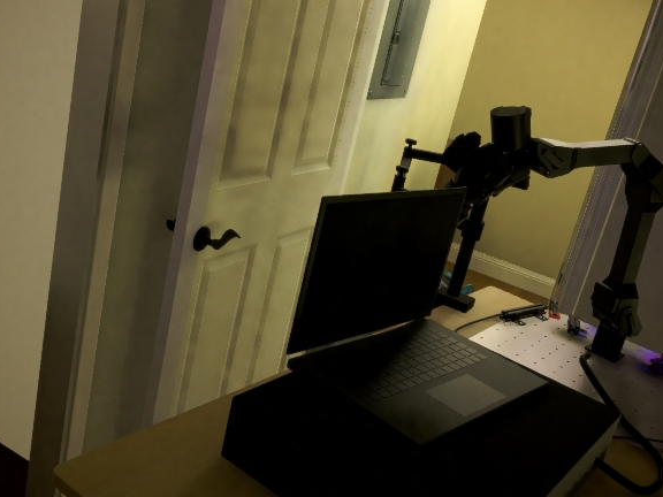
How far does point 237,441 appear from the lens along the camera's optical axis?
0.945 metres

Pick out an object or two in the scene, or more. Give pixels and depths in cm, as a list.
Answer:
- laptop [363, 238]: 105.5 cm

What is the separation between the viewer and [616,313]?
1.491m

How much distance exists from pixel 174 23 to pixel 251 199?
0.520 m

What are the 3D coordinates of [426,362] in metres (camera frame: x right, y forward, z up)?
(0.138, 1.114, -0.167)

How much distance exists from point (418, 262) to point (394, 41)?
72.25 inches

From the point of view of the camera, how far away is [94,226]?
1.748 m

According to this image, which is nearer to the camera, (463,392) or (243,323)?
(463,392)

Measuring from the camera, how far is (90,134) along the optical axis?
1686 millimetres

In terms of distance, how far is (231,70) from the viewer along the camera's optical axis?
1.791 metres

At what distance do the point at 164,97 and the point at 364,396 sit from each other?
1.091 metres

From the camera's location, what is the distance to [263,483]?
3.047 ft

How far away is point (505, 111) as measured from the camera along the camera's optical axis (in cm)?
126.8

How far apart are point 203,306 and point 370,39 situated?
0.973m

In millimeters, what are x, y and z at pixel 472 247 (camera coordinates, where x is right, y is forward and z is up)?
(299, 1622, 1)

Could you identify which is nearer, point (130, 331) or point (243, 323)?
point (130, 331)

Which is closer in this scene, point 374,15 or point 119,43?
point 119,43

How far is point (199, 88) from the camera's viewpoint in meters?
1.757
